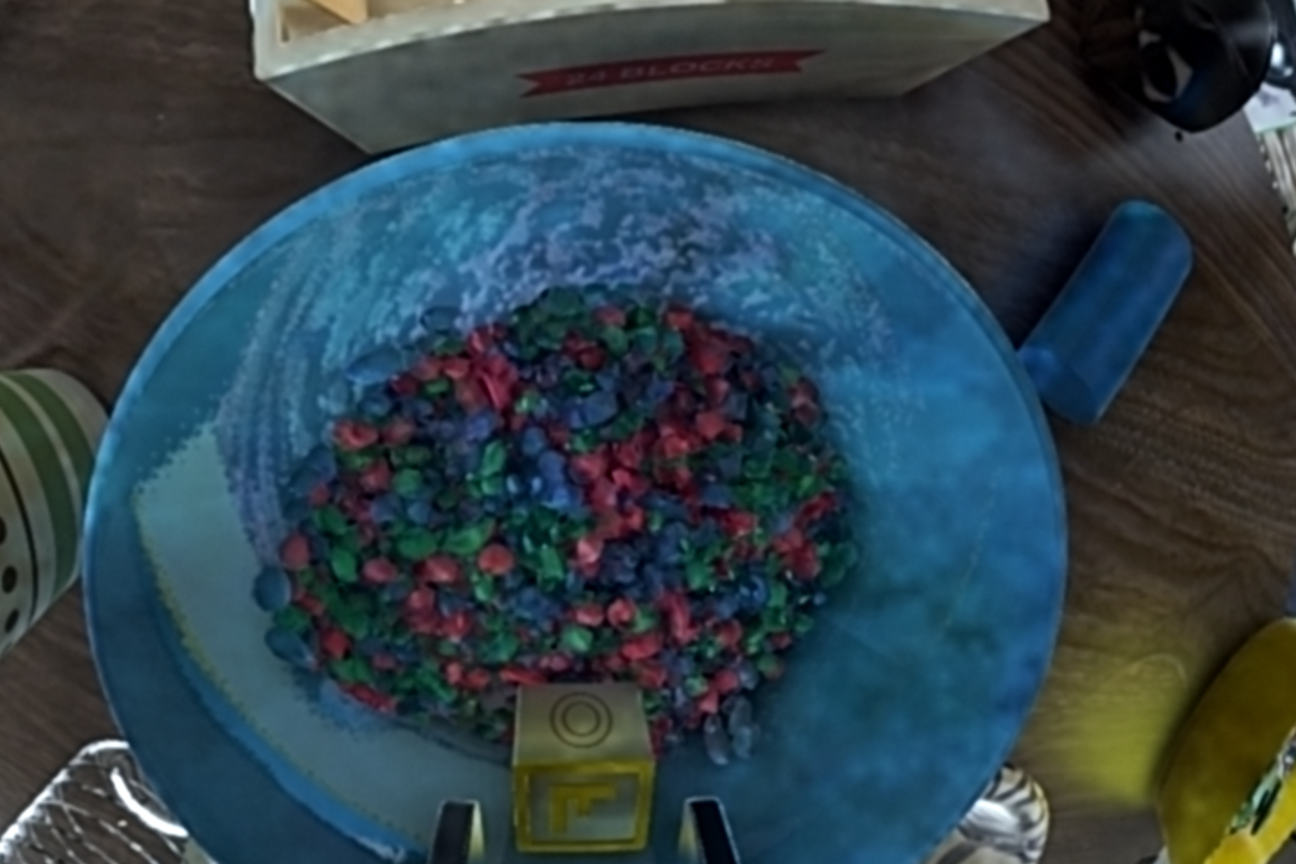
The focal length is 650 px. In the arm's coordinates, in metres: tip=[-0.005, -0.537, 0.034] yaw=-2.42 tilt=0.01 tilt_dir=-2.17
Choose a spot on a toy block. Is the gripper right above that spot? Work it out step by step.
Toy block: at (607, 758)
Where the gripper would land: (578, 807)
Gap right in the image ≈ 0.006 m
Gap up in the image ≈ 0.012 m
Image right, in the arm's axes = (cos(yaw), sin(yaw)) = (cos(-2.42), sin(-2.42)) = (-0.751, -0.661)
Image up, in the arm's axes = (-sin(yaw), cos(yaw)) = (0.661, -0.751)
Move = gap right × image right + gap up × image up = 0.006 × (-0.751, -0.661) + 0.012 × (0.661, -0.751) = (0.003, -0.013) m
New position = tip + move = (-0.005, -0.537) + (0.003, -0.013) = (-0.002, -0.550) m
Length of the move = √(0.003² + (-0.013)²) = 0.013 m
Lined up (within 0.02 m)? 0.013 < 0.02, so yes
